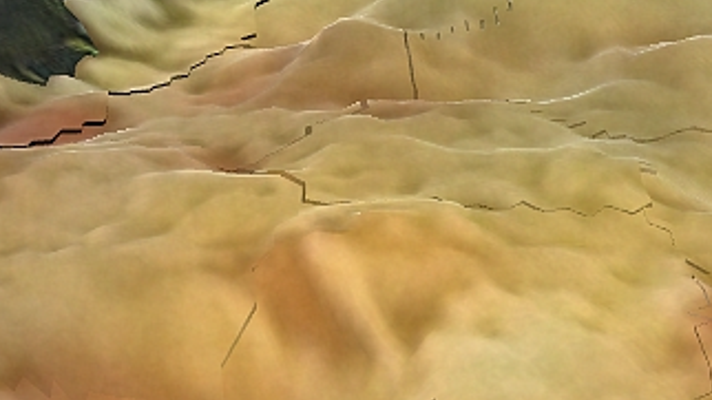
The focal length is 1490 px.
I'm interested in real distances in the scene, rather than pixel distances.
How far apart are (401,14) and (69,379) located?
0.550 ft

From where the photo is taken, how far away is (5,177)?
26.4cm

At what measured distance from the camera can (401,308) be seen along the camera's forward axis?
22.2 cm

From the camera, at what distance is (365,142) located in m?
0.276

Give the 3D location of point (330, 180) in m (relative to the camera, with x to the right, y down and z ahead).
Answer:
(-0.004, -0.003, 0.261)

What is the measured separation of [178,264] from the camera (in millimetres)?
236

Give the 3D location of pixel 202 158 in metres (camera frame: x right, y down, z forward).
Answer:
(-0.030, -0.008, 0.290)

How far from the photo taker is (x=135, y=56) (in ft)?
1.178

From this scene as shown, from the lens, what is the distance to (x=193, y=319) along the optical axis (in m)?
0.231

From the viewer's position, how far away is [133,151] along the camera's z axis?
0.279 metres

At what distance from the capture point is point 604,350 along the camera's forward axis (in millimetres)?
214

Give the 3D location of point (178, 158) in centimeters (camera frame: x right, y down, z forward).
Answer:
(-3.3, -0.8, 28.1)

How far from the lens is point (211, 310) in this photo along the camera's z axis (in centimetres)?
23.2
